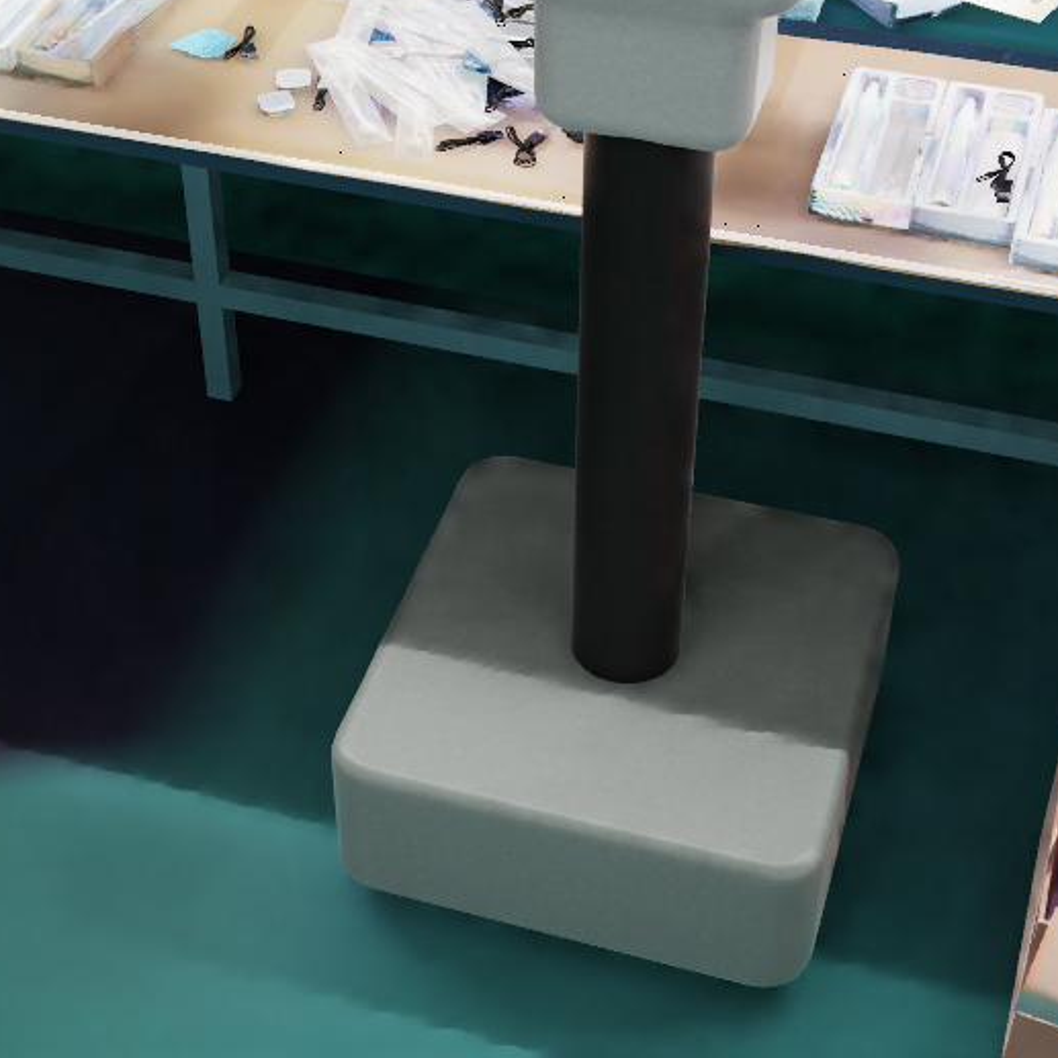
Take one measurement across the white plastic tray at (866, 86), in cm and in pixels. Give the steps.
True span ~ 10.7 cm
Edges: (830, 132), (924, 159)
Span in the image = sqrt((924 - 830)**2 + (159 - 132)**2) = 98 px
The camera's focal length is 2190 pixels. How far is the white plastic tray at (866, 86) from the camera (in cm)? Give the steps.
Depth = focal length * true span / span in the image = 2190 * 10.7 / 98 = 239.1 cm
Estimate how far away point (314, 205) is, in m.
3.758
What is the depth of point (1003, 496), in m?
3.145
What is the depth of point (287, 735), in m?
2.842
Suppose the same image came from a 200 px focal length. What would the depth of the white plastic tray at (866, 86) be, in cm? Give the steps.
Depth = focal length * true span / span in the image = 200 * 10.7 / 98 = 21.8 cm
